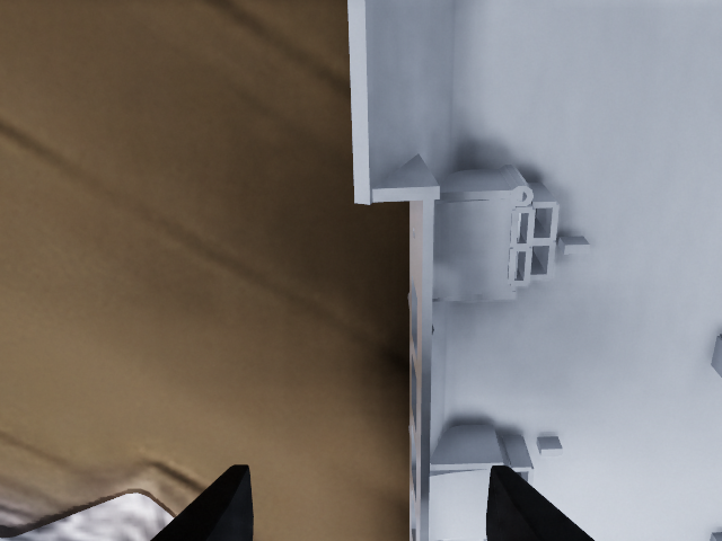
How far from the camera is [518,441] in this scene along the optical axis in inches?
6.47

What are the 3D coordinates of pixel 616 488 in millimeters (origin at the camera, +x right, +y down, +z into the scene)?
(63, 54, 173)

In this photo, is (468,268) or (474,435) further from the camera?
(474,435)

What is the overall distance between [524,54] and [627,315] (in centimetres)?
6.2

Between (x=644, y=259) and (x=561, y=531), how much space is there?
75 millimetres

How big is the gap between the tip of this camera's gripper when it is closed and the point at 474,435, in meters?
0.047

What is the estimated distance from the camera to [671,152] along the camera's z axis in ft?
0.452

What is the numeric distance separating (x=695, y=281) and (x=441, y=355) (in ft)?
0.185

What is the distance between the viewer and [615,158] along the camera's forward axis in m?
0.138

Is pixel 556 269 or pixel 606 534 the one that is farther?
pixel 606 534

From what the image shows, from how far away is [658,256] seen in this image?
14.7cm

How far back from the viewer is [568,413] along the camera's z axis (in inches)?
6.45

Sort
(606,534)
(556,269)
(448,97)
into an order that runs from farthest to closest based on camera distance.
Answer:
(606,534), (556,269), (448,97)

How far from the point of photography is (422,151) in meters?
0.119

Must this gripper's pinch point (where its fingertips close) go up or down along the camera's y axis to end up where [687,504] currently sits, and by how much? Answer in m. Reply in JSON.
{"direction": "down", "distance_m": 0.020}

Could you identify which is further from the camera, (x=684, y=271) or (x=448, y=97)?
(x=684, y=271)

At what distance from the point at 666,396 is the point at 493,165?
0.232 ft

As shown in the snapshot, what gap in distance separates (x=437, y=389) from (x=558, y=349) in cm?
2.9

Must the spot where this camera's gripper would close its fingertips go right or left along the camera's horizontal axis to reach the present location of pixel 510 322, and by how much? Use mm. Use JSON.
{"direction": "right", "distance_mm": 31}

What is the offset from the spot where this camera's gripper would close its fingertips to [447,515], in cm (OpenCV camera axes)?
(1.8, 1.6, 3.6)

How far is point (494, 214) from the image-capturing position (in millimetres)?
129

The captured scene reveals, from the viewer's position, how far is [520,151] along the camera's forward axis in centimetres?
13.8

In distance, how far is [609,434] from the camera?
0.546 feet

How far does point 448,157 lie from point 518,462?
72 millimetres

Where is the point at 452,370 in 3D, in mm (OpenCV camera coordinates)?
(21, 23, 158)

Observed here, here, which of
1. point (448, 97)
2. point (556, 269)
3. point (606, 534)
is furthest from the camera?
point (606, 534)

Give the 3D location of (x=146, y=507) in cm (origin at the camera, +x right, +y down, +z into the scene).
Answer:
(-5.5, 6.0, 17.8)
